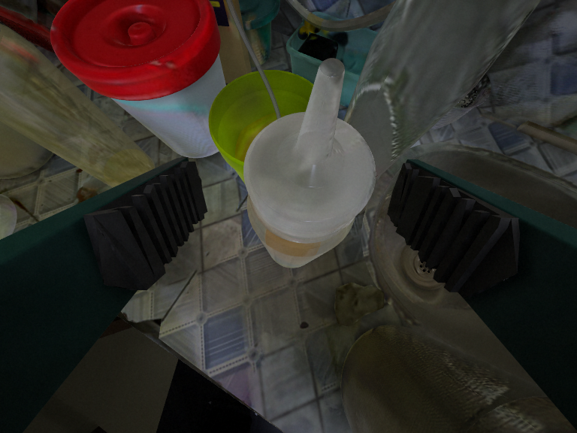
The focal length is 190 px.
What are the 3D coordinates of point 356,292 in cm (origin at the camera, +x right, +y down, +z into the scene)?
(9.4, 10.5, 26.6)

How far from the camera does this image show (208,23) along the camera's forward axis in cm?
19.3

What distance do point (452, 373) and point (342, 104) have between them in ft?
1.301

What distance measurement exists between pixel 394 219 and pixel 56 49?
0.325m

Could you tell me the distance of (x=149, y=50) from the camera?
0.628 ft

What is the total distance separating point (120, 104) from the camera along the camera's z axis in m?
0.220

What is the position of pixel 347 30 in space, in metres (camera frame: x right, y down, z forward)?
(0.083, -0.262, 0.269)

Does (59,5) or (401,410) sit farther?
(59,5)

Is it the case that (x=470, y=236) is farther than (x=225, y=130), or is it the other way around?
(x=225, y=130)

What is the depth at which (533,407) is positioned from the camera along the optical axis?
0.094m

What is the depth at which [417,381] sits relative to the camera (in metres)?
0.142

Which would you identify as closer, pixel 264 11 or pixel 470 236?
pixel 470 236

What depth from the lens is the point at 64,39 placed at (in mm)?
190

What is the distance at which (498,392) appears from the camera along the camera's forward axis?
110 mm

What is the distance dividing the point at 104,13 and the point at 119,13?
0.017 metres

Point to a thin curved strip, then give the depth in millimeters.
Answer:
(300, 9), 310 millimeters

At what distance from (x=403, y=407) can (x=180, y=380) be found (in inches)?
32.65

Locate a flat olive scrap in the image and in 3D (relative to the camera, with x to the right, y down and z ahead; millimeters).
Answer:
[358,300], at (97, 116, 265)

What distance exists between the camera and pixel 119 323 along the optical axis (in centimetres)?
69.8
